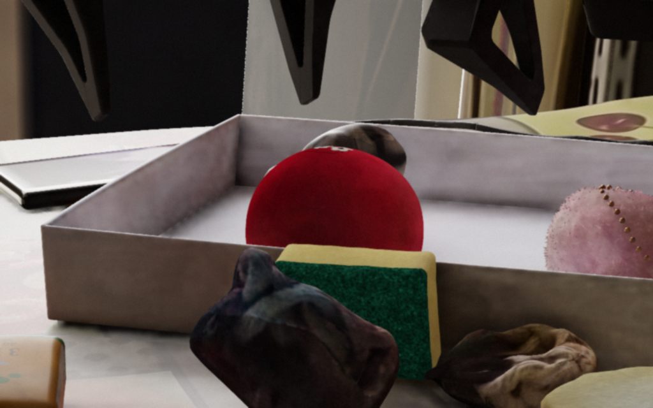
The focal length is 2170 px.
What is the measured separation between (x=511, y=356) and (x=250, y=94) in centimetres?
200.7

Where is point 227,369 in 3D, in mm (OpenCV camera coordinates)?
(-33, 56, 729)

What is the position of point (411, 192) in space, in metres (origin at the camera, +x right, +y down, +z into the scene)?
(0.035, -0.005, 0.878)

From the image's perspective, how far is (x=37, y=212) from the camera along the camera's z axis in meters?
1.065

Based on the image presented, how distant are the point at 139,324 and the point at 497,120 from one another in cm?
48.4

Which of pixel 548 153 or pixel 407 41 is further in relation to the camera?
pixel 407 41

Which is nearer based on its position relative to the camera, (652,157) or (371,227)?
(371,227)

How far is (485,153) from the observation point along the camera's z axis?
106.2 cm

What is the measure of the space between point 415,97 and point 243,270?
1.551 meters

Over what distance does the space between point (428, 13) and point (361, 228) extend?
105 mm

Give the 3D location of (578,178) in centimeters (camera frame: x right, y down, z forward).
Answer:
(12.2, -1.3, 105.1)

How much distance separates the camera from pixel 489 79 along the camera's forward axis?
81.3 centimetres

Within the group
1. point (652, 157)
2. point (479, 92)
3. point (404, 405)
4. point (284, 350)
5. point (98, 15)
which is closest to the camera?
point (284, 350)

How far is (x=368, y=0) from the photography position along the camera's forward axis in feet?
7.829

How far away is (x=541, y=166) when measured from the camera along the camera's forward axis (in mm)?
1056

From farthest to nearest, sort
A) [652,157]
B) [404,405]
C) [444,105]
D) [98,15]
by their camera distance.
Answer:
[444,105]
[652,157]
[98,15]
[404,405]

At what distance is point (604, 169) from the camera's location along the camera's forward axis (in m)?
1.047

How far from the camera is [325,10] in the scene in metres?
0.886

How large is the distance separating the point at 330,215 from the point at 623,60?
108.1 cm

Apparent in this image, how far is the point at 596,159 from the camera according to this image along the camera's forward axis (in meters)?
1.047

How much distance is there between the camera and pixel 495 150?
3.479 feet

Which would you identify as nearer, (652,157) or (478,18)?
(478,18)

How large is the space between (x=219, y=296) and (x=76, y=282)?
59 mm
